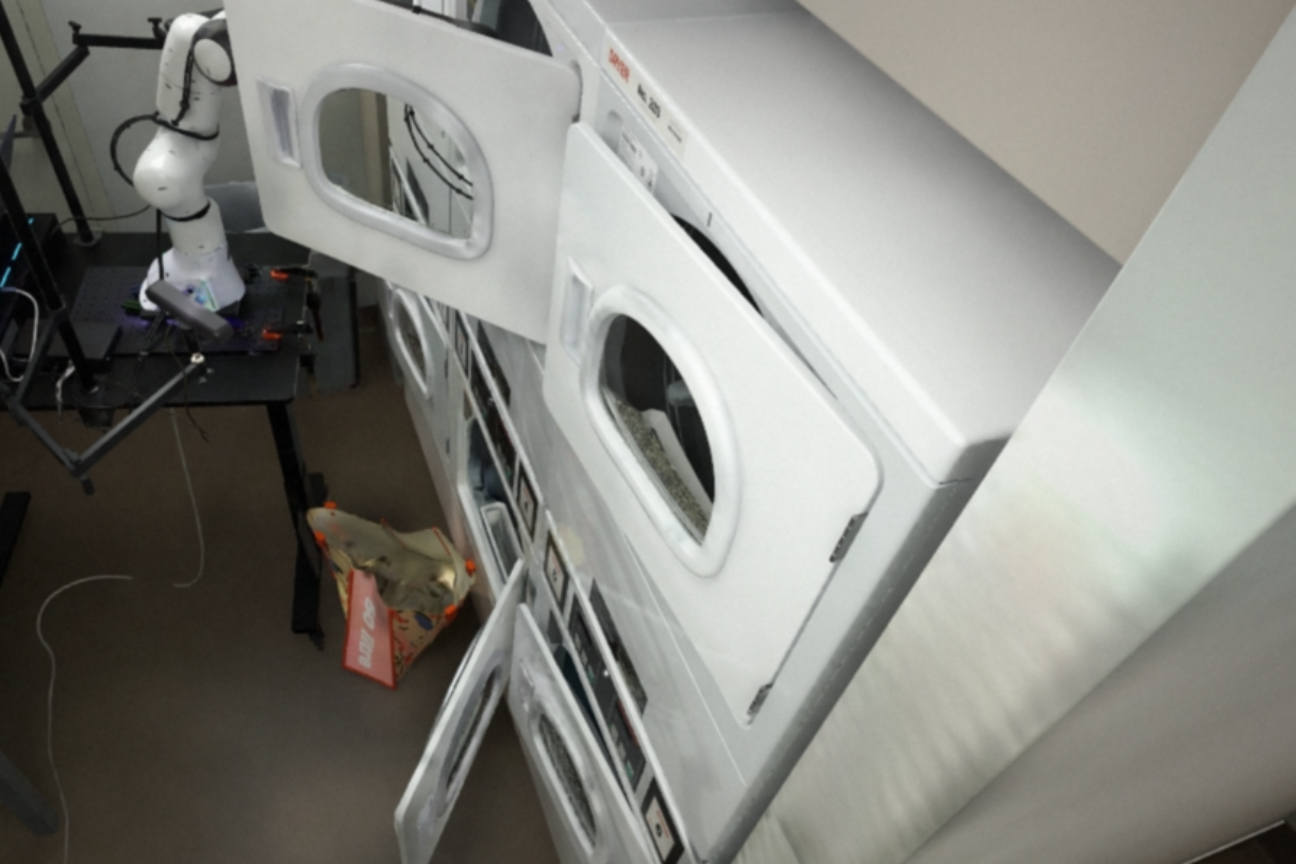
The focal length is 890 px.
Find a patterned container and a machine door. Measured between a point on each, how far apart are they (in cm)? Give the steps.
Patterned container: pixel (380, 635), depth ≈ 245.0 cm
Machine door: pixel (570, 728), depth ≈ 170.9 cm
Offset across the image ≈ 50.9 cm
Depth offset = 245.0 − 170.9 = 74.1 cm
Total distance = √(offset across the image² + depth offset²) = √(50.9² + 74.1²) = 89.9 cm
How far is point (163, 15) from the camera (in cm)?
257.2
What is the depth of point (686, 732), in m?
1.223
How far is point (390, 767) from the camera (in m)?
2.458
